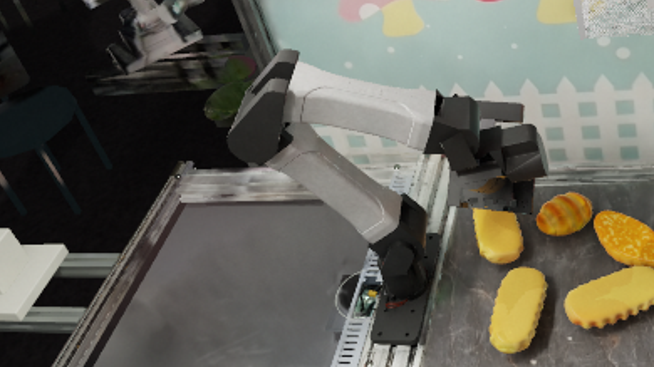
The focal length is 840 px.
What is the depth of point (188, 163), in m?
1.628
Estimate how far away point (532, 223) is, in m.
1.307
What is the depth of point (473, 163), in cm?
104.1
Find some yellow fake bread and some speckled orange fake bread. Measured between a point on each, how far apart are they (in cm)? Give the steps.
Yellow fake bread: pixel (636, 289), depth ≈ 112.3 cm
Speckled orange fake bread: pixel (639, 238), depth ≈ 118.5 cm
Offset in the image plane ≈ 5.9 cm
Depth offset = 118.5 − 112.3 = 6.2 cm
Distance = √(offset in the image plane² + depth offset²) = √(5.9² + 6.2²) = 8.6 cm
